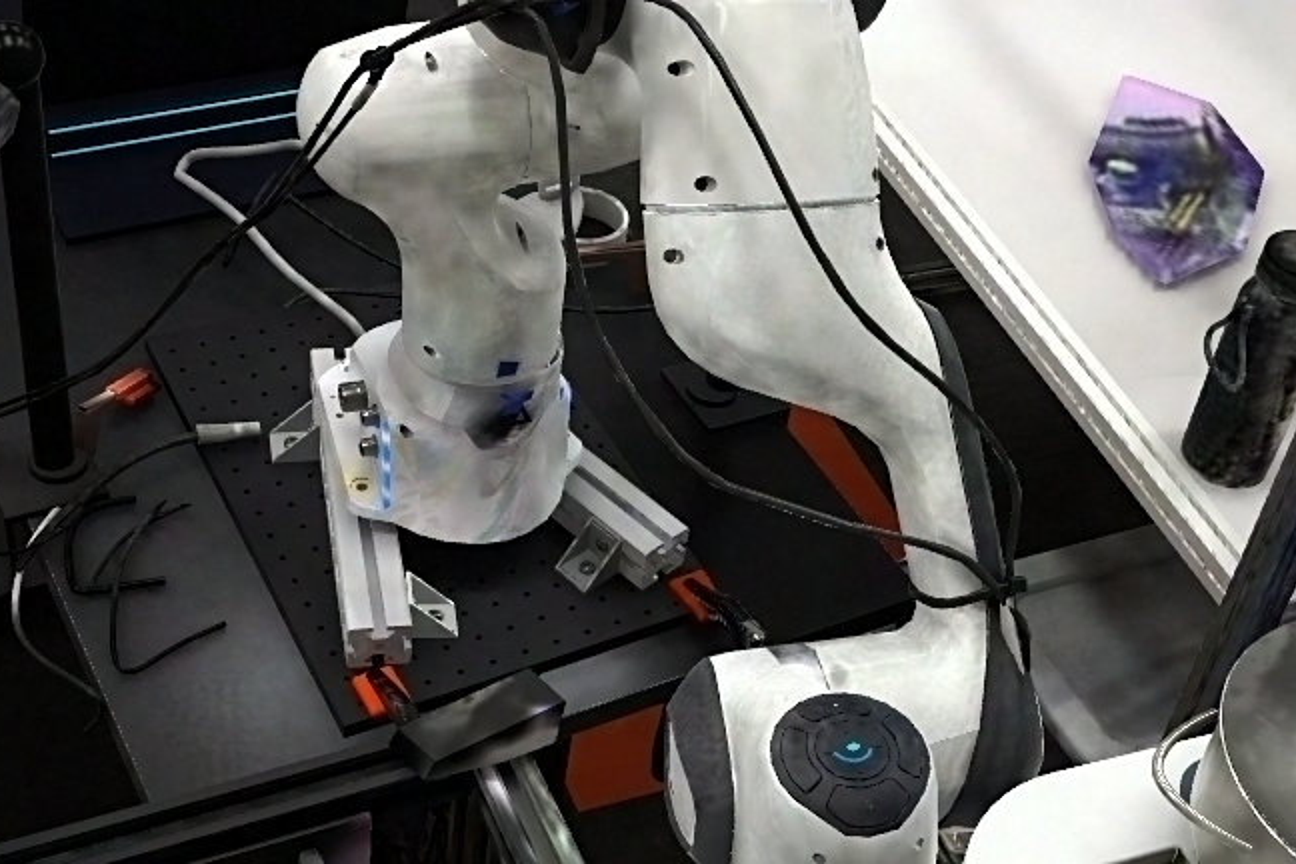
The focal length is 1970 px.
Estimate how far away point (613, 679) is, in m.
1.440
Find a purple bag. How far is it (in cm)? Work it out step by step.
Pixel: (1183, 183)
Endpoints: (1089, 160), (1253, 214)
Apparent span = √((1253 - 1089)² + (214 - 160)²) = 173 px
Real span ≈ 18.3 cm
Depth = focal length · real span / apparent span = 1970 · 18.3 / 173 = 208.4 cm
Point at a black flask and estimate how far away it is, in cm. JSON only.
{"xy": [1283, 341], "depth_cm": 166.0}
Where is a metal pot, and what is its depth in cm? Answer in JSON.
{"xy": [1233, 827], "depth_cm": 59.8}
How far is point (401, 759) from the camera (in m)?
0.666
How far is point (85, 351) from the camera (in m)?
1.620
